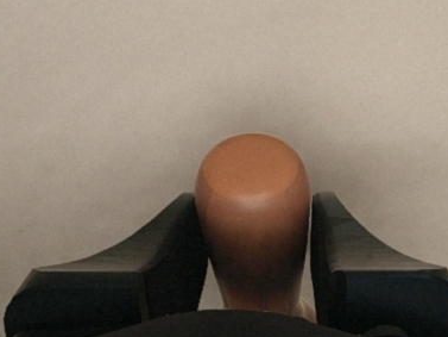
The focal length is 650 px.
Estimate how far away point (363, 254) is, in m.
0.131
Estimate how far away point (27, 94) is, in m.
0.258
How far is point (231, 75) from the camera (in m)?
0.255
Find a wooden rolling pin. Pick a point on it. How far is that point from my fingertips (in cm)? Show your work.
Where the fingertips would meet: at (258, 223), depth ≈ 18.4 cm
Wooden rolling pin: at (248, 255), depth ≈ 15.5 cm
Ahead = object depth - fingertip depth = 15.5 - 18.4 = -2.9 cm
Right of the fingertips ≈ -0.1 cm
Down from the fingertips ≈ 0.6 cm
Straight-line distance = √(ahead² + right² + down²) = √((-2.9)² + (-0.1)² + 0.6²) = 3.0 cm
